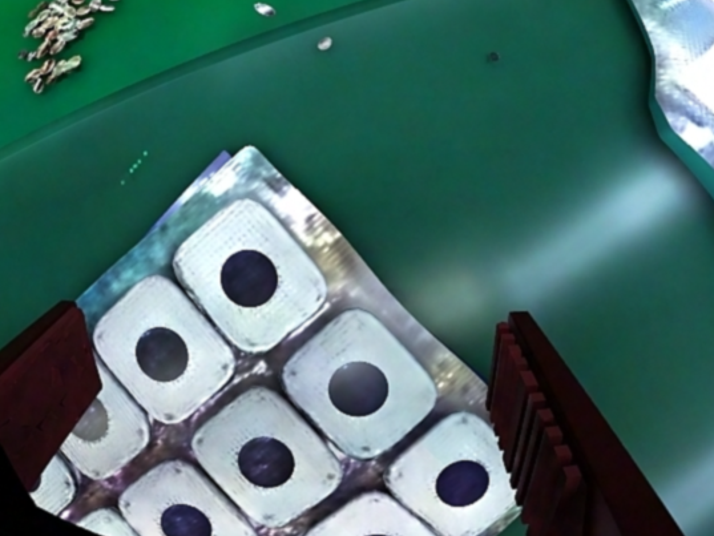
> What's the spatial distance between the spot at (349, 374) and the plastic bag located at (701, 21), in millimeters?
213 mm
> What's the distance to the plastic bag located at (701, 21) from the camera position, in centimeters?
16.5 cm
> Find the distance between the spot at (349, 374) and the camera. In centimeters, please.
15.3 cm
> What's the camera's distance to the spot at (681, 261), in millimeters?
172 mm
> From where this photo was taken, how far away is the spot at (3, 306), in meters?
0.161 m
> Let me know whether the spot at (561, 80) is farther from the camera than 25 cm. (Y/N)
N
